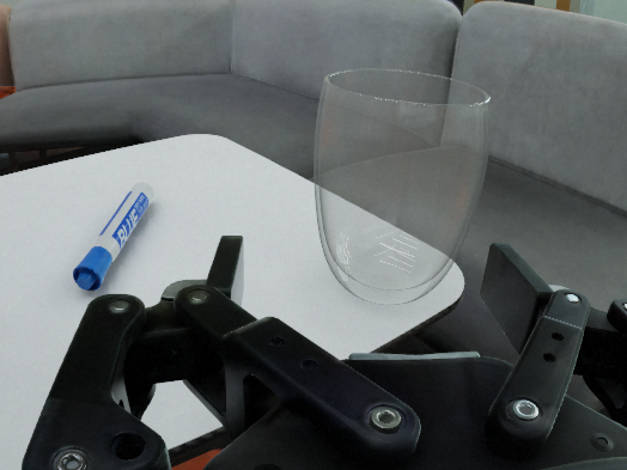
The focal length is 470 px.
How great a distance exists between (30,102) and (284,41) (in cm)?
96.8

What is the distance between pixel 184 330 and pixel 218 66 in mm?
2030

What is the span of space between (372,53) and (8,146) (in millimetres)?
1235

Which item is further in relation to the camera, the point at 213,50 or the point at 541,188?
the point at 213,50

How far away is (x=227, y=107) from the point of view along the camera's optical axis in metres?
1.35

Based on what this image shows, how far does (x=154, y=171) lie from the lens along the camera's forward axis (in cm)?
40.4

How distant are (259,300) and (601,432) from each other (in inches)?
7.81

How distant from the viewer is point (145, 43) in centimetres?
181.5

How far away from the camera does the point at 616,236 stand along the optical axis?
29.13 inches

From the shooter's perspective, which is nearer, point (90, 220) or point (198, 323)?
point (198, 323)

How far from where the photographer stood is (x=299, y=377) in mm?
80

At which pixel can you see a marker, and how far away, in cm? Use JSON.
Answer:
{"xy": [140, 199], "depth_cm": 31.8}

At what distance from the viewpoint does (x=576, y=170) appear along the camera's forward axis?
3.055ft

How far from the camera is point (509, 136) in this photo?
1.05m

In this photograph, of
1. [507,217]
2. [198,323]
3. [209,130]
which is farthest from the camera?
[209,130]

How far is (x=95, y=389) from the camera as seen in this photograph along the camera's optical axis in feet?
0.25

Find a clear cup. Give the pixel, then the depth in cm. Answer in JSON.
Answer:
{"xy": [390, 175], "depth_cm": 19.4}

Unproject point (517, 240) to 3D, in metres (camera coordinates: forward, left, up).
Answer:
(0.688, -0.318, -0.012)

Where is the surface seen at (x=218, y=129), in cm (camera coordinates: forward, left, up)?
(117.8, 24.5, 27.2)
